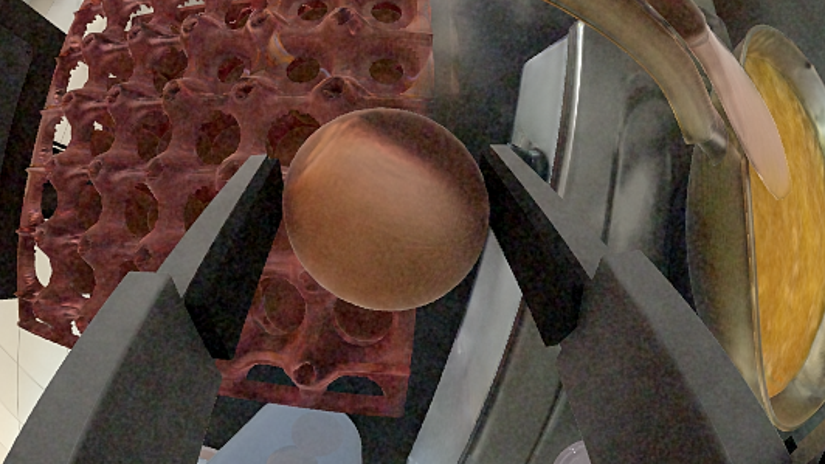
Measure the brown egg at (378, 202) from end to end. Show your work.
Actual size ≈ 3.8 cm
Opposite edges: (311, 135), (458, 282)
Apparent size = sqrt((458 - 311)^2 + (282 - 135)^2) = 208 px
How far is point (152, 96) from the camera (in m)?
0.199
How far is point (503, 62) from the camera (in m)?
0.337
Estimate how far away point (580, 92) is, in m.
0.213
